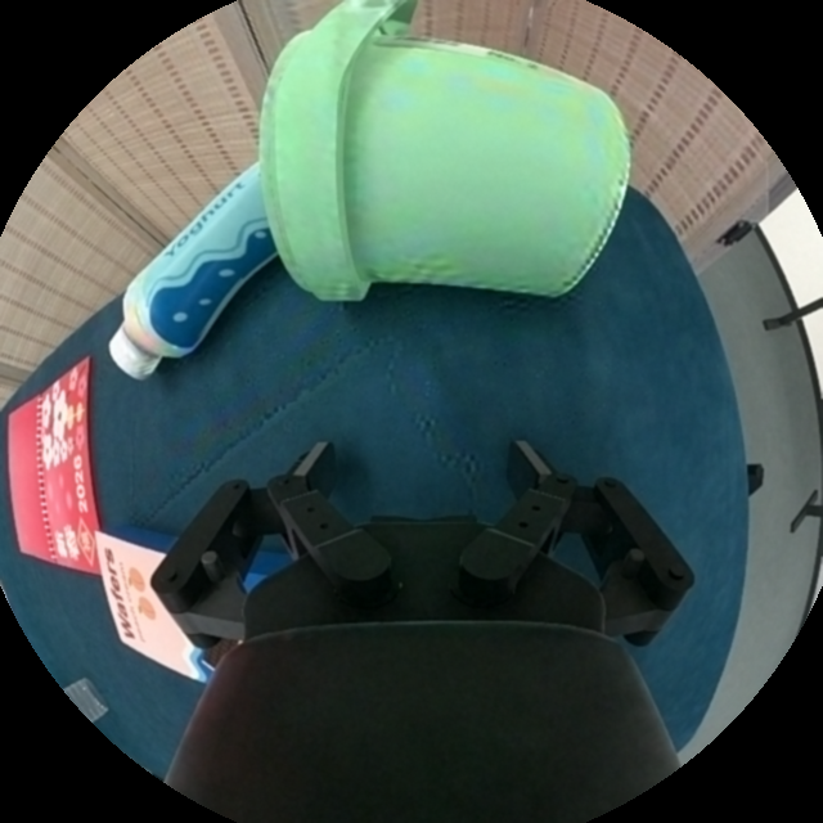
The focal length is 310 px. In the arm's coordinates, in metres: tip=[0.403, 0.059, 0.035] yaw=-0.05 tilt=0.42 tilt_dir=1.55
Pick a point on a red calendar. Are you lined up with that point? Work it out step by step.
Red calendar: at (67, 436)
Where the gripper would land: (421, 455)
Error right in the picture ≈ -0.354 m
Error up in the picture ≈ -0.002 m
Picture right, in the arm's axes = (cos(yaw), sin(yaw)) = (cos(-0.05), sin(-0.05)) = (0.999, -0.050)
Picture up, in the arm's axes = (-sin(yaw), cos(yaw)) = (0.050, 0.999)
Move = error right * picture right + error up * picture up = -0.354 * (0.999, -0.050) + (-0.002) * (0.050, 0.999) = (-0.354, 0.016) m
New position = tip + move = (0.403, 0.059) + (-0.354, 0.016) = (0.049, 0.075) m
Distance to move = sqrt((-0.354)^2 + 0.016^2) = 0.354 m
Lined up (within 0.02 m)? 0.354 >= 0.02, so no
